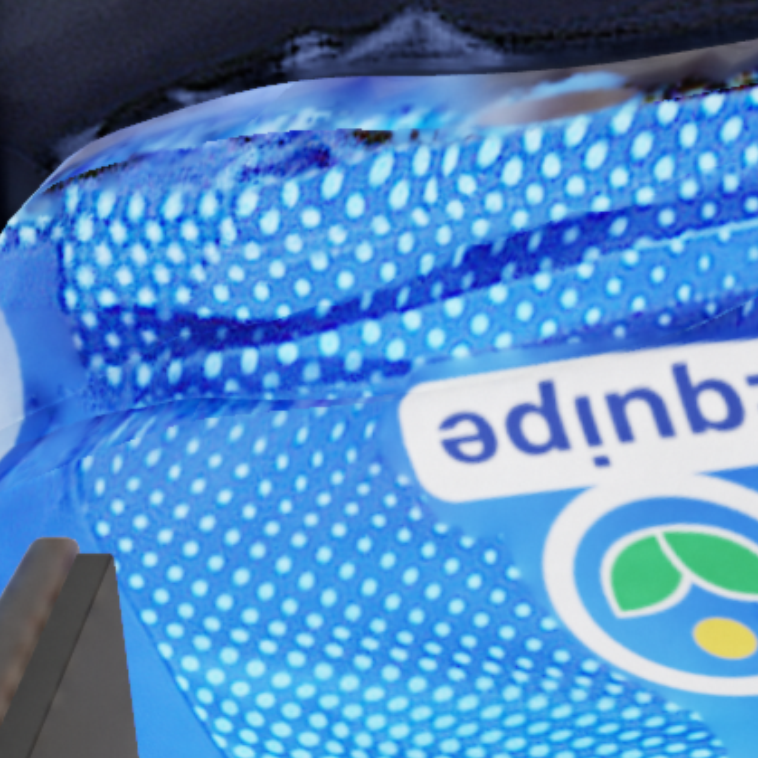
how much to nudge the hand left or right for the folded jersey @ (x=100, y=234)
Answer in a sentence. -> Compared with the fingertips, the folded jersey @ (x=100, y=234) sits off to the side by 100 mm left.
Am I, at my fingertips, closer than 500 mm to pixel (x=163, y=666)? Write 1 for yes and 0 for no. -> 1
Estimate the left/right move needed to align the gripper with pixel (x=625, y=26). Answer in a sentence. -> The horizontal offset in the image from the tool tip to pixel (x=625, y=26) is 9 mm right.
Distance from the jaw tips to pixel (x=625, y=26) along the approach axis? Answer in a sentence. -> The forward distance from the fingertips along the tool axis to pixel (x=625, y=26) is 232 mm.
